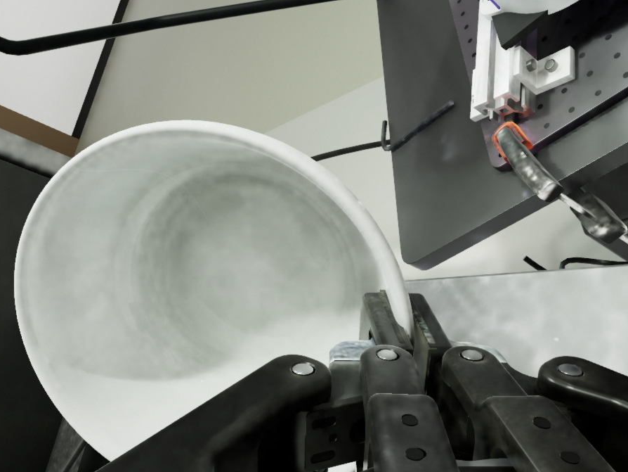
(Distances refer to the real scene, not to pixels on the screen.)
**Question:** Let me check the distance from the spot at (555, 440) to the spot at (474, 345).
**Answer:** 5.2 centimeters

**Question:** Let me check the distance from the spot at (362, 415) to the spot at (517, 460).
**Answer:** 3.6 centimeters

**Question:** Let me check the distance from the spot at (107, 408) to the spot at (131, 197).
**Answer:** 6.9 centimeters

